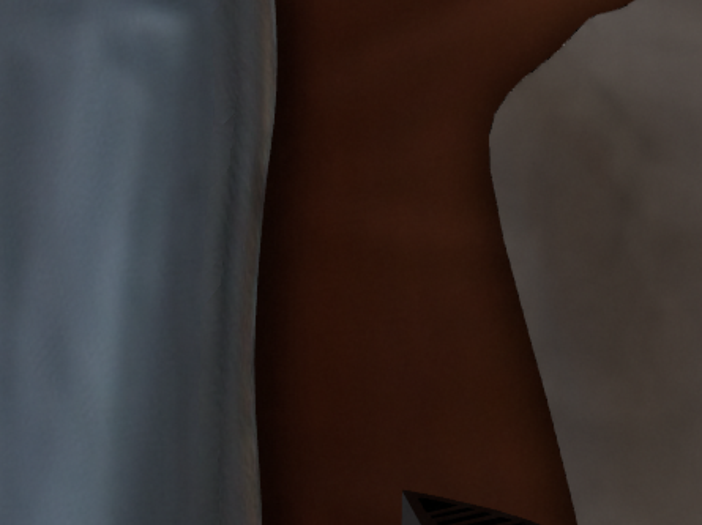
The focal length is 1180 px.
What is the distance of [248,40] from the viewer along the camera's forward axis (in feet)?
0.779

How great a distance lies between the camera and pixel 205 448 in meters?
0.208

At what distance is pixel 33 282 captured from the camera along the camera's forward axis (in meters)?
0.222

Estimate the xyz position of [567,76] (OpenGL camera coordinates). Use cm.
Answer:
(3.9, 3.4, -22.3)

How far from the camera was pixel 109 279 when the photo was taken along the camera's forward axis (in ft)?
0.708

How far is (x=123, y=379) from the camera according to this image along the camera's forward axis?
21.0 cm

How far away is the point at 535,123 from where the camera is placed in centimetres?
22.0

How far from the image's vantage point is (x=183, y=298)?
0.698 ft

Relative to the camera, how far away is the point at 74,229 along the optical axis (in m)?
0.221

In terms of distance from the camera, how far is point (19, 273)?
0.734 feet
